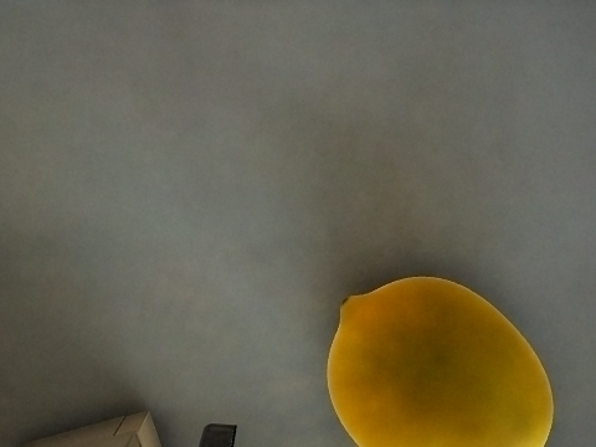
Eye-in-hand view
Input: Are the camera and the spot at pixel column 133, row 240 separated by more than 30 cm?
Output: No.
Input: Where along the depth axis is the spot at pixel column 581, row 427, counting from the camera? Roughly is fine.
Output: Depth: 24 cm.
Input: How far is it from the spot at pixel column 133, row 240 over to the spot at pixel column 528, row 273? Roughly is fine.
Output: 12 cm or so.
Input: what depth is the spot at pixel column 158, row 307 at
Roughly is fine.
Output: Somewhere near 23 cm.
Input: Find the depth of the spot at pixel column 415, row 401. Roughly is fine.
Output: It's about 18 cm away.
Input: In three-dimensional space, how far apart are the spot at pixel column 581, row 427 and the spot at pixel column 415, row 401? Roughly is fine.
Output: Best guess: 8 cm.
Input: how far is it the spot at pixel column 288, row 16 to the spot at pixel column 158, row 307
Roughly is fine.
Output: It's about 10 cm.
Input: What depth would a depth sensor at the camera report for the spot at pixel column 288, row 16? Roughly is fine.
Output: The camera is 22 cm from the spot at pixel column 288, row 16.
